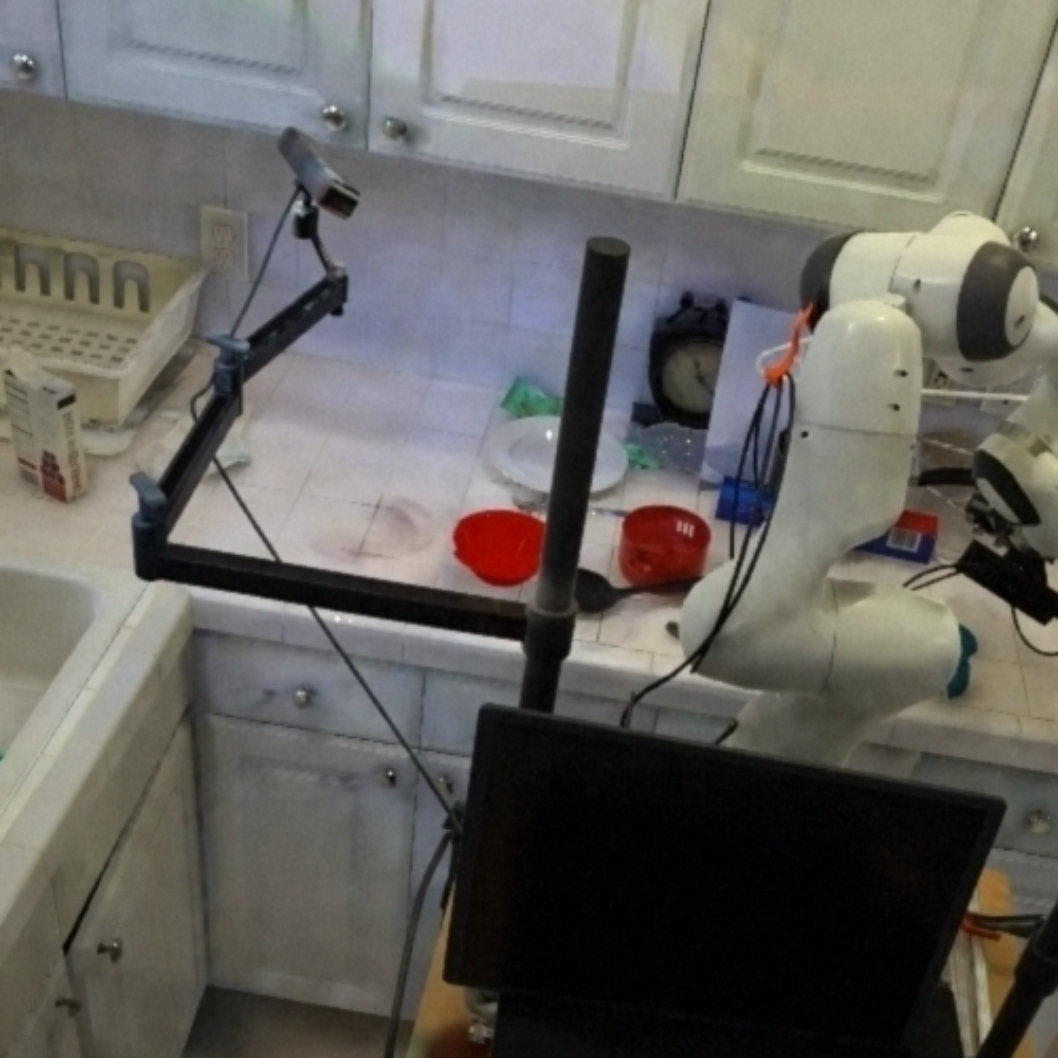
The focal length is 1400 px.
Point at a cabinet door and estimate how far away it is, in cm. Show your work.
Pixel: (282, 832)
Endpoints: (205, 857), (410, 872)
Apparent size = √((410 - 205)² + (872 - 857)²) = 206 px
Real size ≈ 30.8 cm
Depth = focal length · real size / apparent size = 1400 · 30.8 / 206 = 209.3 cm
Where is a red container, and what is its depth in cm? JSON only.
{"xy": [654, 544], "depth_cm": 195.7}
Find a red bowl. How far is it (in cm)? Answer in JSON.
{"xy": [508, 536], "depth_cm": 190.5}
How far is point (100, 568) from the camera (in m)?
1.78
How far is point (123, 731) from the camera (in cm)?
159.2
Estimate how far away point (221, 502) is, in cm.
192.0
